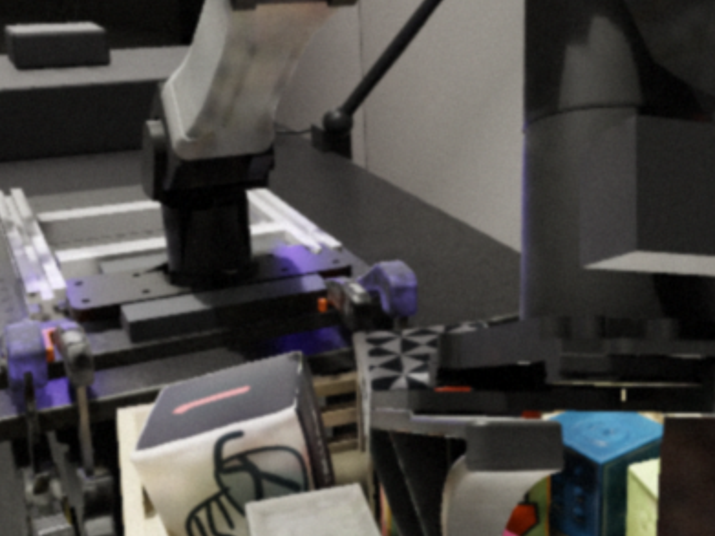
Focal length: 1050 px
Please give distance of pixel (136, 461) from the large cube at pixel (214, 452). Give it in centimeters. Number only.
3.5
Work out how far pixel (161, 361) is from the camera's viewpoint. Give it in centimeters. Number only.
74.6
I want the one farther from the camera, pixel (575, 26) or the large cube at pixel (214, 452).
large cube at pixel (214, 452)
What depth would a depth sensor at the camera report for pixel (136, 461), in centimeters? Number only.
51.6
dist pixel (297, 361) to pixel (161, 361), in centimeters? Number only.
20.3
Find the difference in distance from the camera, pixel (326, 533) versus pixel (527, 244). Give it in centimeters. Number only.
20.2
